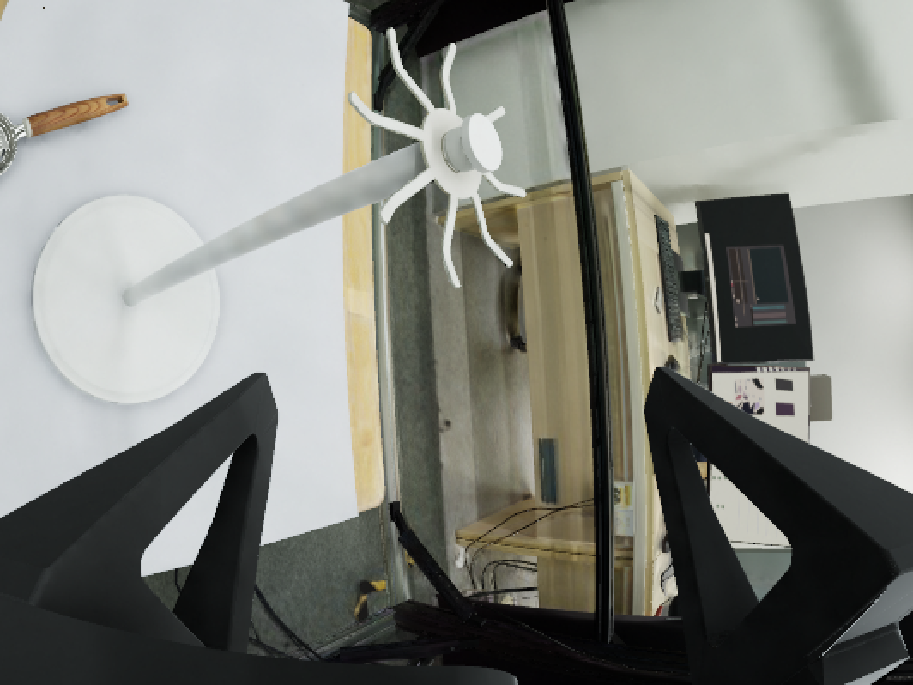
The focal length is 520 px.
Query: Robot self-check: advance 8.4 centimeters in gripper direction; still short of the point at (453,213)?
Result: Yes
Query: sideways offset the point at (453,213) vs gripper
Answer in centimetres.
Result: Lining my fingers up with the point at (453,213) takes a sideways move of 0.1 centimeters to the left.
